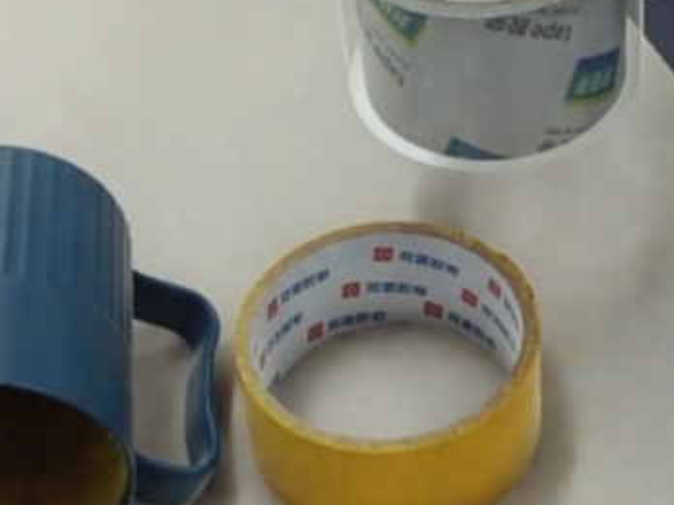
Along the camera's viewing axis, the clear tape roll seen at (456, 57) is 0.631 m out.
The spot at (671, 2) sits 1.960 m from the camera.
The photo places the yellow tape roll seen at (442, 275) at a depth of 0.673 m.
